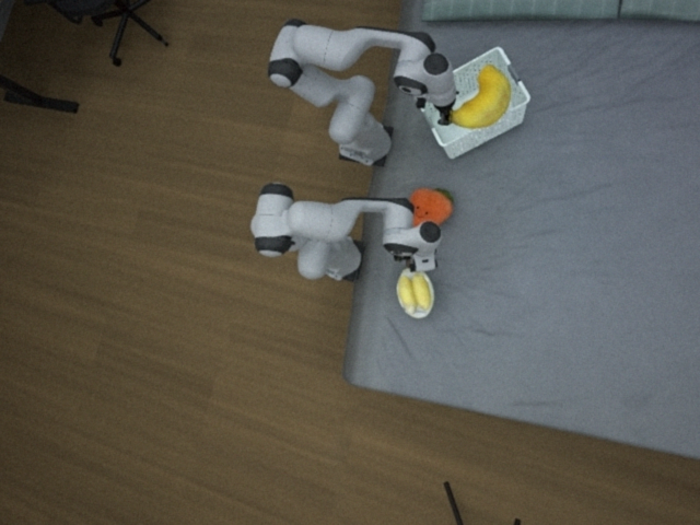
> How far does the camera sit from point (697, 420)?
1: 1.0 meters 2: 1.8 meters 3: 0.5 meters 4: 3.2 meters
2: 1.8 meters
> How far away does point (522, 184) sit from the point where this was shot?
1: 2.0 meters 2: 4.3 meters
1: 2.0 meters
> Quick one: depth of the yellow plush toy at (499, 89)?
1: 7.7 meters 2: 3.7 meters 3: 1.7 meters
3: 1.7 meters
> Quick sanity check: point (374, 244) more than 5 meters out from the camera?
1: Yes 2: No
2: No
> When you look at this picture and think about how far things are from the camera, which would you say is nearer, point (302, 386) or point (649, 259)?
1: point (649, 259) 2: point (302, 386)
1: point (649, 259)
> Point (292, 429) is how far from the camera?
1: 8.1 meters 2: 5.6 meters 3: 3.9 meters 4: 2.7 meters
4: 2.7 meters
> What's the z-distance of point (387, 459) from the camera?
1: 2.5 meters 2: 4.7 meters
1: 2.5 meters
